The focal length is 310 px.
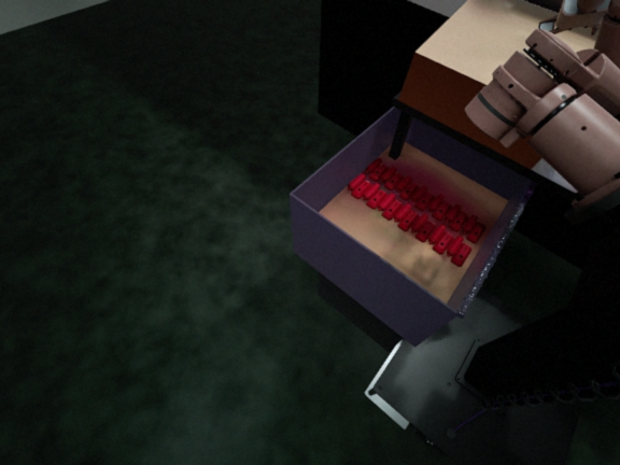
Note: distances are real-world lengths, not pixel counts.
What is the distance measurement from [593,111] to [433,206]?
714 millimetres

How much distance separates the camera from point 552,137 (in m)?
0.42

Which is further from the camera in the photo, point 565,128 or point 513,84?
point 513,84

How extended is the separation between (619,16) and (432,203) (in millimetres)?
688

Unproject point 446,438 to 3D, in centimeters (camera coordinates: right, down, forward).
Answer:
(42.0, 62.2, 90.2)

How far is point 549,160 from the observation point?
17.45 inches

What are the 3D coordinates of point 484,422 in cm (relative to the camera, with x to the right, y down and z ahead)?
(55.4, 59.2, 92.1)

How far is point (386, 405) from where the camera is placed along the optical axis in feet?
3.61

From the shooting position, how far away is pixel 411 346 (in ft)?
3.43

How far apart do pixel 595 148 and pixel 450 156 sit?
860 millimetres

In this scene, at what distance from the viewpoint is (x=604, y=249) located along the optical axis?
0.51m

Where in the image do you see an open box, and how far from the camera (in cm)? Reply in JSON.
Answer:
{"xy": [385, 269], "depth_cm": 79.5}

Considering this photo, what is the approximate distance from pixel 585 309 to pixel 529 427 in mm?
711

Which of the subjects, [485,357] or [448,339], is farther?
[448,339]

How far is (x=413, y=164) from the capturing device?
49.08 inches

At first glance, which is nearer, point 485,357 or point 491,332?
point 485,357

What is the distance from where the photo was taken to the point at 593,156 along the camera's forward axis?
0.39 metres

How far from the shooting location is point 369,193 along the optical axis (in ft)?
3.71
